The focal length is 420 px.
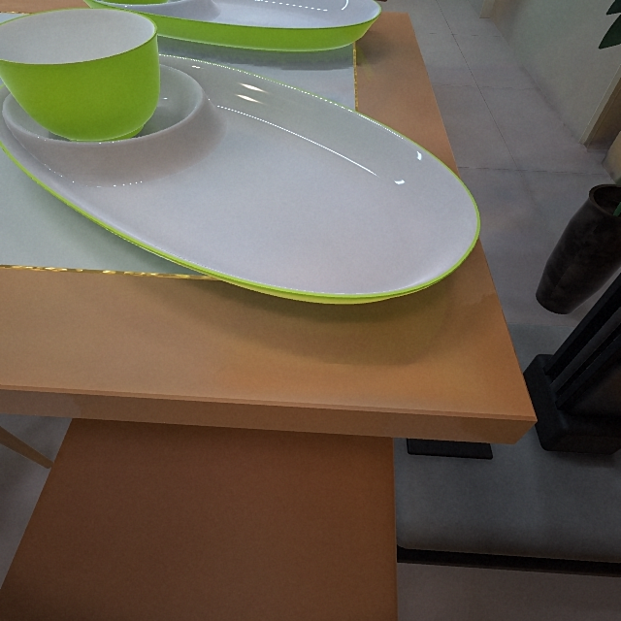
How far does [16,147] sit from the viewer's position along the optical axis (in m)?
0.278

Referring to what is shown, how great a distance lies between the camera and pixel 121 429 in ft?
1.580

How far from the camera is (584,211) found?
3.365ft

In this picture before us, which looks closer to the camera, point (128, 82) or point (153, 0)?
point (128, 82)

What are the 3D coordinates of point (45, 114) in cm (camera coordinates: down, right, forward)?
(-13.1, -17.8, 28.3)

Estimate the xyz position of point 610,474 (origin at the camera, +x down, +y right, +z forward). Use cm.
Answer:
(28.4, 51.9, 72.7)

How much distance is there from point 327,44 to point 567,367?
1.972 ft

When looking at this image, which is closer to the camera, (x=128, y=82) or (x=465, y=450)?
(x=128, y=82)

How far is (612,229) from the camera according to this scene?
0.978 meters

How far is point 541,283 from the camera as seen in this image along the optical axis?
3.984 feet

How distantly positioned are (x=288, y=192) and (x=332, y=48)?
0.898 feet

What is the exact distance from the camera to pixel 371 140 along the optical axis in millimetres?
299

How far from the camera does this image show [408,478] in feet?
2.348

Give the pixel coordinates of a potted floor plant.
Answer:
(584, 250)

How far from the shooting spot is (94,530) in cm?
41.8

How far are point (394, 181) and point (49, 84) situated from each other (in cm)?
22.8

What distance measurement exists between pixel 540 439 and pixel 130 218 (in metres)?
0.775

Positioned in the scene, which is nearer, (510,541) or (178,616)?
(178,616)

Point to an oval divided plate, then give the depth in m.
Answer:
(276, 200), 0.280 m

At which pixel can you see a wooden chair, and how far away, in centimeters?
(30, 451), 83.8 centimeters
